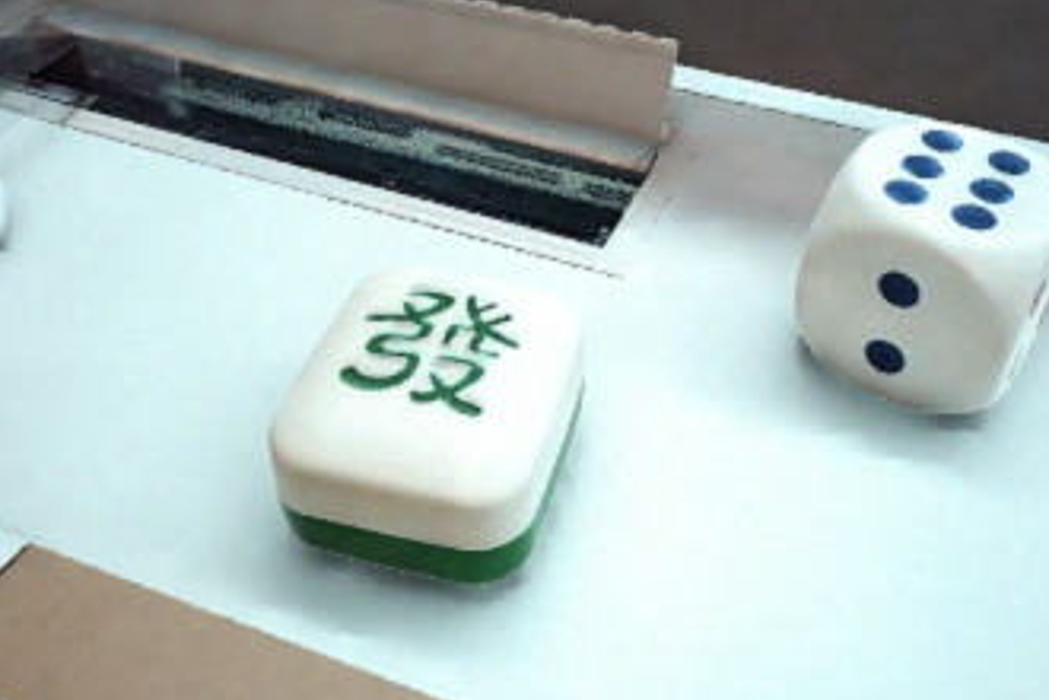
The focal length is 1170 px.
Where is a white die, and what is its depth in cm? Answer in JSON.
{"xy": [983, 240], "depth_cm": 39.8}
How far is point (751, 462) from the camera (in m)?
0.424
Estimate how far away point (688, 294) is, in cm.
49.6
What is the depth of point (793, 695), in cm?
35.3
